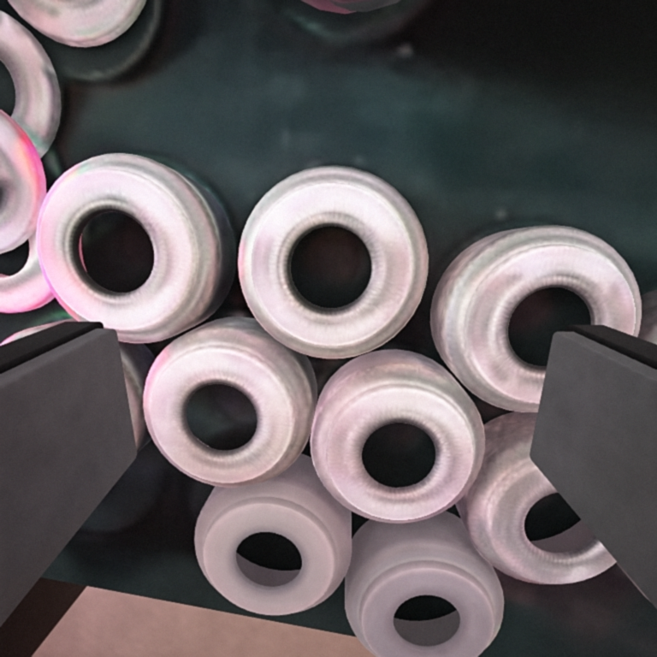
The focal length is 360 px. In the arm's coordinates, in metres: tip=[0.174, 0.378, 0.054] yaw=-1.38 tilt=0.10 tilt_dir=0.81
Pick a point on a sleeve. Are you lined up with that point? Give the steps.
Sleeve: at (561, 259)
Spot straight below the gripper: (341, 330)
Offset right in the image ~ 0.070 m
Offset up in the image ~ 0.024 m
Image right, in the arm's axes = (cos(yaw), sin(yaw)) = (cos(-1.38), sin(-1.38)) = (0.190, -0.982)
Image up, in the arm's axes = (-sin(yaw), cos(yaw)) = (0.982, 0.190)
Move = offset right * image right + offset up * image up = 0.070 * (0.190, -0.982) + 0.024 * (0.982, 0.190) = (0.037, -0.064) m
Goal = tip + move = (0.174, 0.378) + (0.037, -0.064) = (0.211, 0.314) m
Length of the move = sqrt(0.037**2 + (-0.064)**2) = 0.074 m
Lined up (within 0.02 m)? 0.074 >= 0.02, so no
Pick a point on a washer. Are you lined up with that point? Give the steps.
Washer: at (24, 47)
Spot straight below the gripper: (341, 330)
Offset right in the image ~ -0.119 m
Offset up in the image ~ 0.099 m
Image right, in the arm's axes = (cos(yaw), sin(yaw)) = (cos(-1.38), sin(-1.38)) = (0.190, -0.982)
Image up, in the arm's axes = (-sin(yaw), cos(yaw)) = (0.982, 0.190)
Move = offset right * image right + offset up * image up = -0.119 * (0.190, -0.982) + 0.099 * (0.982, 0.190) = (0.075, 0.136) m
Goal = tip + move = (0.174, 0.378) + (0.075, 0.136) = (0.249, 0.514) m
Length of the move = sqrt(0.075**2 + 0.136**2) = 0.155 m
Lined up (within 0.02 m)? 0.155 >= 0.02, so no
